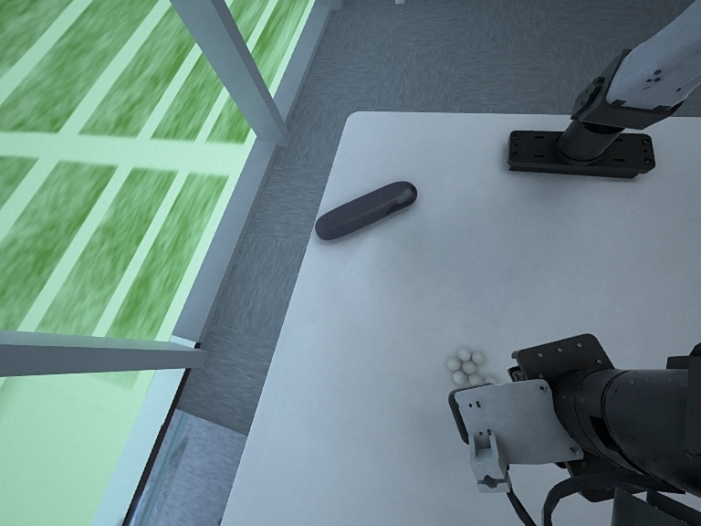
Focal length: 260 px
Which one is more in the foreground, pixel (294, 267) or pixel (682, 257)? Pixel (682, 257), I think.
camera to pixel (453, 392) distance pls It's 23.0 cm away.
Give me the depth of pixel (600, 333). It's about 34.8 cm away.
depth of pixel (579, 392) Looks like 17.0 cm.
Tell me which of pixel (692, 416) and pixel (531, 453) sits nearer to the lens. pixel (692, 416)
